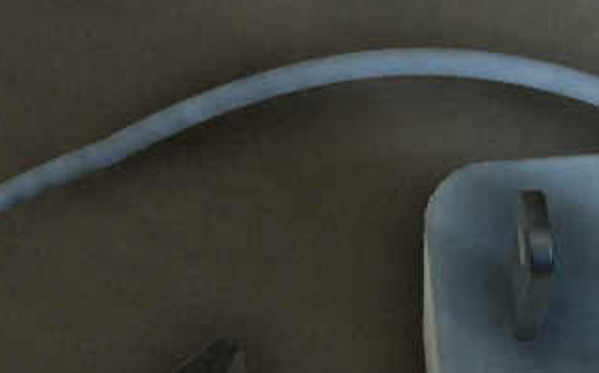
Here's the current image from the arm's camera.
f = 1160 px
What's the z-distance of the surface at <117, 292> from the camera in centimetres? Around 12.4 cm.
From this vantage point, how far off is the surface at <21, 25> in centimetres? Around 14.2 cm.
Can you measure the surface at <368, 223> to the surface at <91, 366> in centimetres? Around 3.2 cm.
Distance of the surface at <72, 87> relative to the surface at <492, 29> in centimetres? Around 5.0 cm.
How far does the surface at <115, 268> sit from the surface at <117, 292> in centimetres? Around 0.3 cm.
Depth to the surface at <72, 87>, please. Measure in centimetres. Around 13.7 cm.
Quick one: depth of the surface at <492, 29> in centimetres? Around 13.5 cm.
